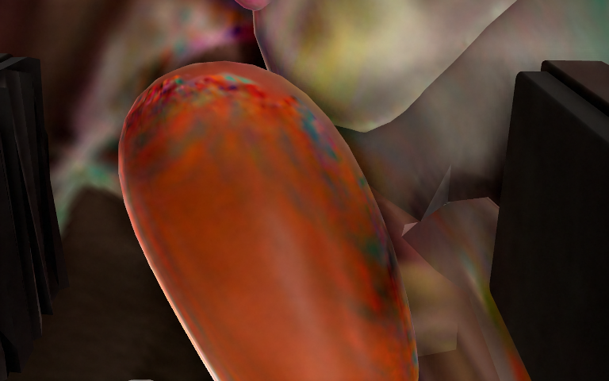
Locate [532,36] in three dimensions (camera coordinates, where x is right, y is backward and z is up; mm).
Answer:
(30, -95, 20)

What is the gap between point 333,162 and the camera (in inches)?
3.40

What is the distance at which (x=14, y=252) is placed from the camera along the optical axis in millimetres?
69

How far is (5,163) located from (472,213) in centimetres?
6.5

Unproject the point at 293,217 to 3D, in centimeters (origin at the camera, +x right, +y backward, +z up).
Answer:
(-0.1, -8.2, -0.3)

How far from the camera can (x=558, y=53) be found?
9.3 cm

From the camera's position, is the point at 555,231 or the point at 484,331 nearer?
the point at 555,231

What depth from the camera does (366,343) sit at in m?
0.09

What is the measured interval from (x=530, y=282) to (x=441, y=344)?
4.2cm

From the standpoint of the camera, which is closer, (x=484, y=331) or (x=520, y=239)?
(x=520, y=239)

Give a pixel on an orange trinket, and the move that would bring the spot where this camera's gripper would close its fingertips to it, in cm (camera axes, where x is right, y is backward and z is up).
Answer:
(221,244), offset (-0.6, 0.0, -0.7)

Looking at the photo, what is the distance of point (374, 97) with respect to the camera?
99mm

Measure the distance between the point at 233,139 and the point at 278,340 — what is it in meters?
0.02

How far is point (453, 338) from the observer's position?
0.11 metres

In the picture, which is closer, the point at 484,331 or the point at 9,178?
the point at 9,178

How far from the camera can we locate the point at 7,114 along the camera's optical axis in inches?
2.63

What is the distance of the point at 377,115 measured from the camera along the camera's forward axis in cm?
10.0
